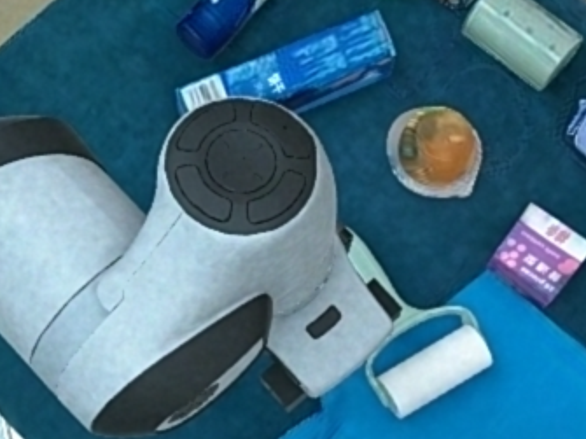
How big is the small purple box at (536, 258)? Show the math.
True span ≈ 7.6 cm
Opposite edges: (514, 290), (562, 224)
Span in the image = √((562 − 514)² + (290 − 224)²) = 82 px
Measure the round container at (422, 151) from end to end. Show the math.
True span ≈ 9.2 cm
Opposite edges: (387, 152), (481, 152)
Span in the image = 481 − 387 = 94 px
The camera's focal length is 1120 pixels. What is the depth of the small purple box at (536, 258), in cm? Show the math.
Distance = focal length × true span / span in the image = 1120 × 7.6 / 82 = 103.8 cm
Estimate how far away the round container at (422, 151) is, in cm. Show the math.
Distance = focal length × true span / span in the image = 1120 × 9.2 / 94 = 109.6 cm
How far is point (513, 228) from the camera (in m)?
1.04
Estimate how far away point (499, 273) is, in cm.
106.2
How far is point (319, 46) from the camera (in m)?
1.09
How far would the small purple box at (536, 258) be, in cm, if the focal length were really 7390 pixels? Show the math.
Distance = focal length × true span / span in the image = 7390 × 7.6 / 82 = 684.9 cm
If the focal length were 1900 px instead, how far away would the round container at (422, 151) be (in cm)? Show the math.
Distance = focal length × true span / span in the image = 1900 × 9.2 / 94 = 186.0 cm
